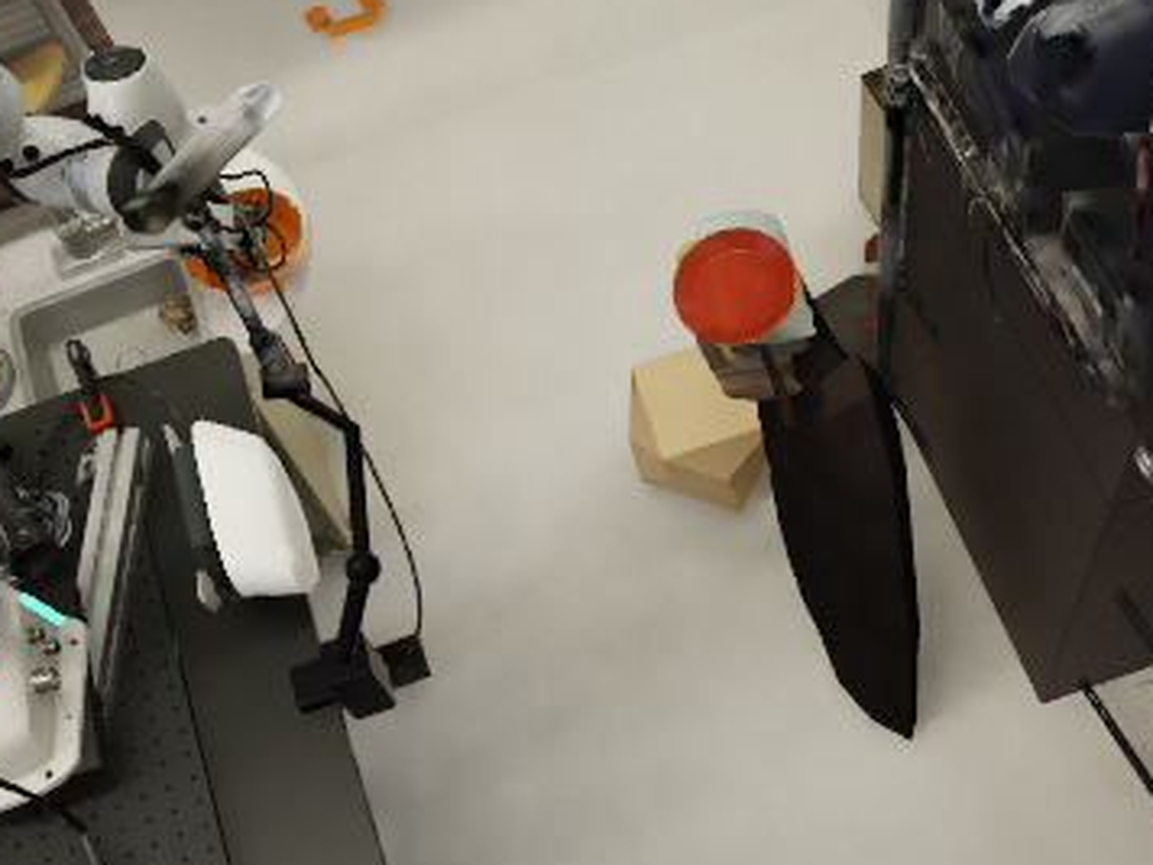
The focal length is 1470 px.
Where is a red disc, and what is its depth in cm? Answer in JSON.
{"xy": [746, 296], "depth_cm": 167.1}
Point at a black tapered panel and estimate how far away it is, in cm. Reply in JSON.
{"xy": [821, 400], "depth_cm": 165.8}
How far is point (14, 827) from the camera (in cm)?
140.5
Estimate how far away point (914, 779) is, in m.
2.106
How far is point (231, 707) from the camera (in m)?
1.445
